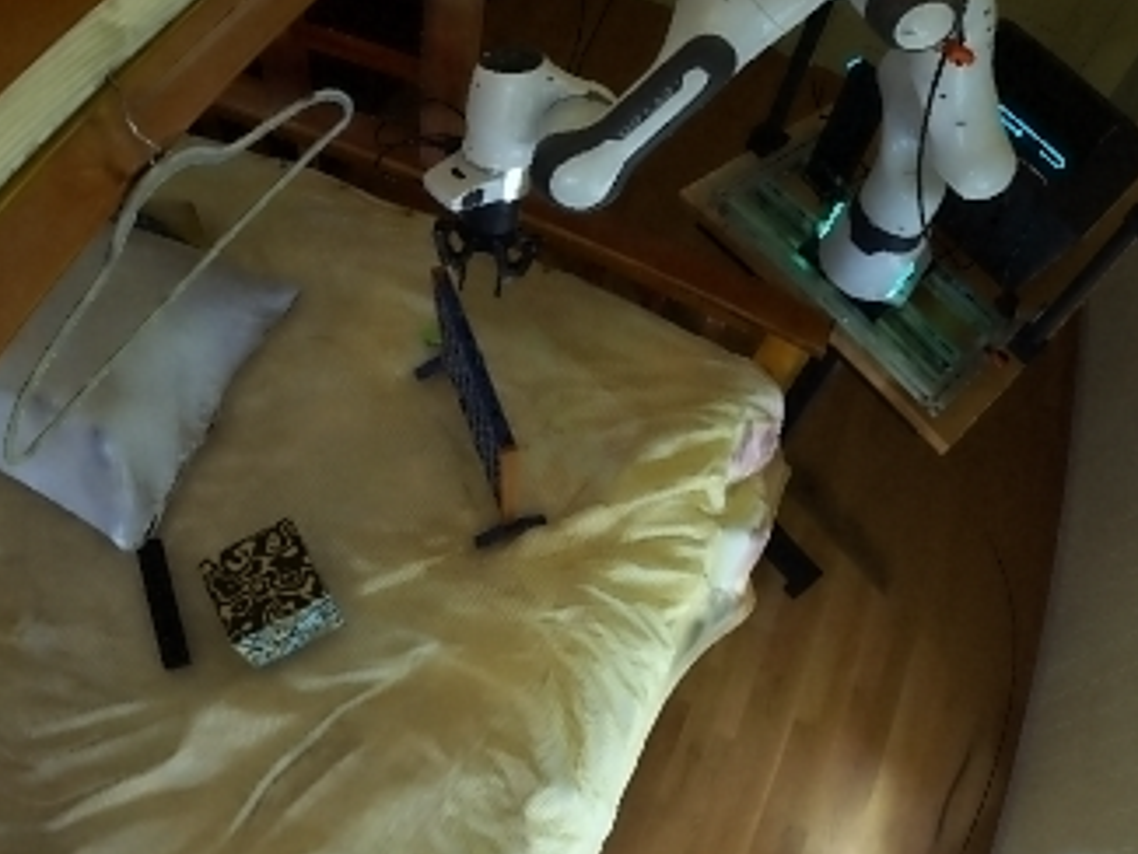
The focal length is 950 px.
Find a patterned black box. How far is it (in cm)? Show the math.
Pixel: (292, 600)
Opposite edges: (241, 539), (295, 646)
Span in pixels = sqrt((295 - 241)**2 + (646 - 539)**2) = 120 px
True span ~ 14.5 cm
Distance = focal length * true span / span in pixels = 950 * 14.5 / 120 = 114.8 cm
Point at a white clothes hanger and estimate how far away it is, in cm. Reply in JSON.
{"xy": [152, 173], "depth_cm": 66.0}
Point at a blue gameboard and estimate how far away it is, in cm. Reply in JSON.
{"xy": [495, 432], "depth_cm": 101.7}
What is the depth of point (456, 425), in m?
1.286
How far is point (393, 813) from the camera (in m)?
1.059
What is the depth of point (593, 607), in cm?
115.4
